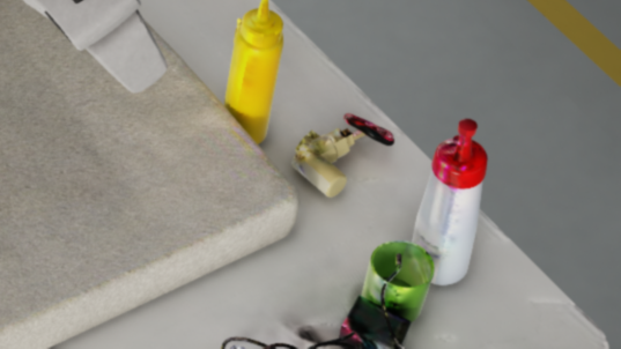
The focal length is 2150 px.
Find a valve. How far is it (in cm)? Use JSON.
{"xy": [305, 161], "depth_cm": 205.9}
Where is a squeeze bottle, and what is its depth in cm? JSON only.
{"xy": [441, 212], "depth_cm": 192.5}
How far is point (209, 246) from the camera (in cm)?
194.5
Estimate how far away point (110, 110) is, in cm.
204.3
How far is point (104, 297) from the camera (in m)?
1.894
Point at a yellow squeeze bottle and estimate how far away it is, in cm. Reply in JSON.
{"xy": [241, 91], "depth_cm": 204.6}
